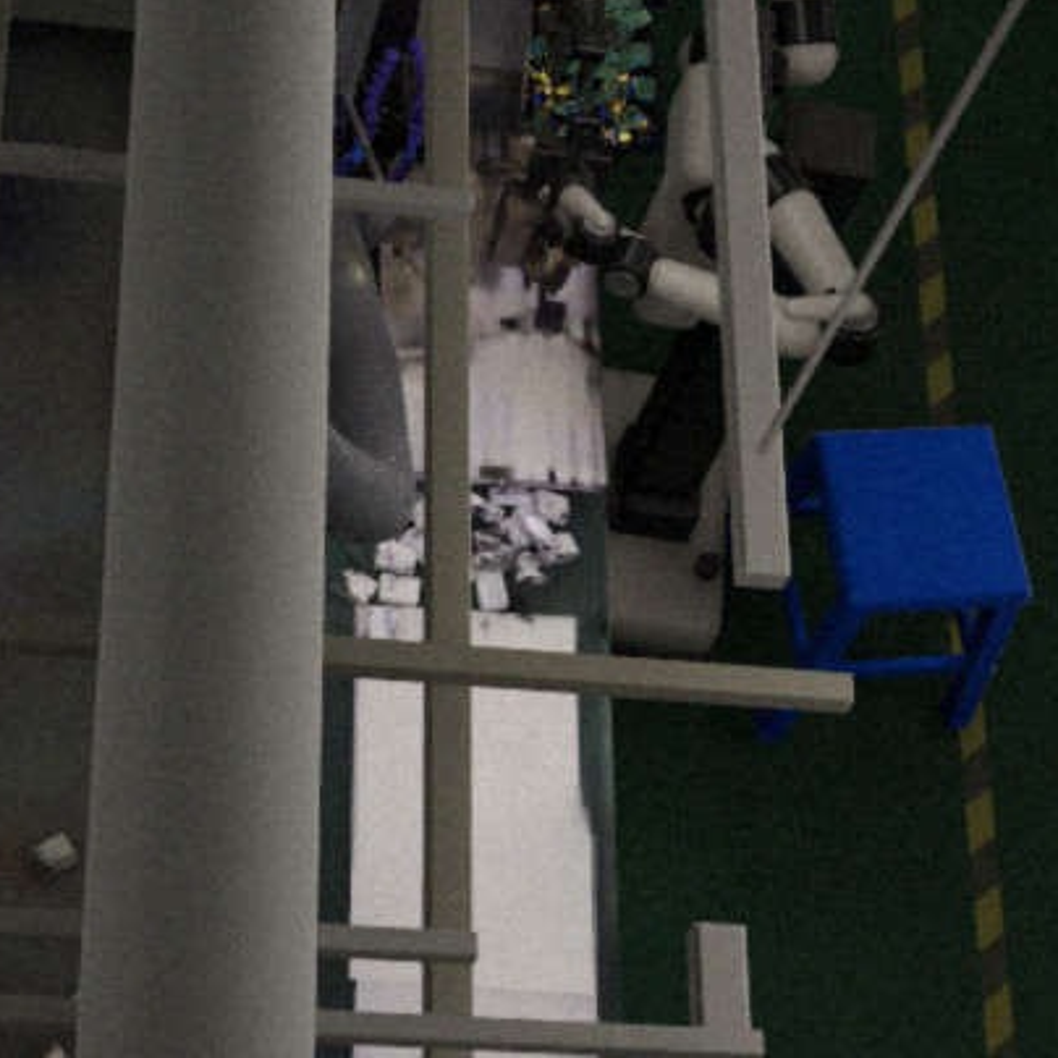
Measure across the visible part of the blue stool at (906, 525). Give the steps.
True span ≈ 39.9 cm
Opposite edges: (906, 429), (906, 674)
Span in pixels = 674 - 429 = 245 px
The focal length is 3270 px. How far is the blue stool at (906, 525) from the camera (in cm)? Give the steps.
Depth = focal length × true span / span in pixels = 3270 × 39.9 / 245 = 532.5 cm
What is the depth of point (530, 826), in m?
4.281
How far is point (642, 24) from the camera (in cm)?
492.5
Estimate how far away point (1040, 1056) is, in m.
5.110
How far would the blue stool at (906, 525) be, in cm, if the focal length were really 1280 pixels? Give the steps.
Depth = focal length × true span / span in pixels = 1280 × 39.9 / 245 = 208.5 cm
